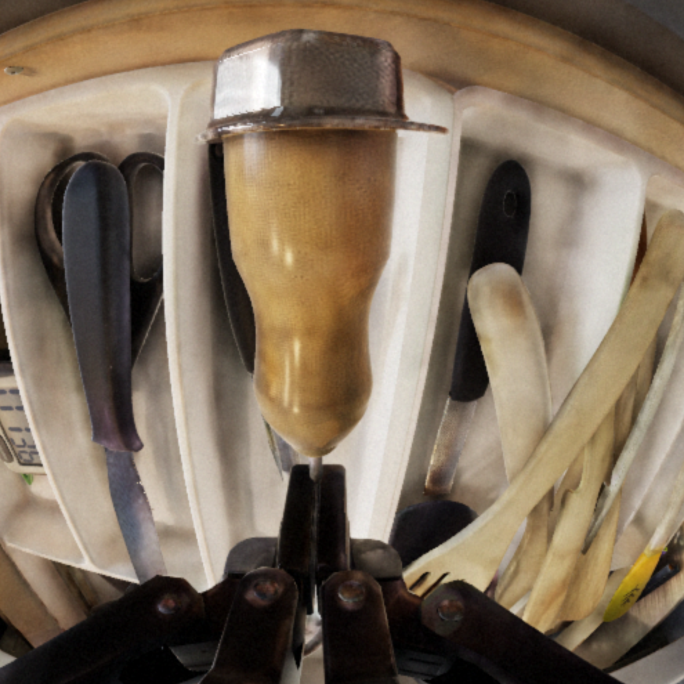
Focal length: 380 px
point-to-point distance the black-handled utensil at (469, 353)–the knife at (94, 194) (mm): 183
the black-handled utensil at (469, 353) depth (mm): 180
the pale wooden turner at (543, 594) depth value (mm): 181
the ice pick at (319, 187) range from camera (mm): 51
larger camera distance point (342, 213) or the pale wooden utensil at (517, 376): pale wooden utensil at (517, 376)
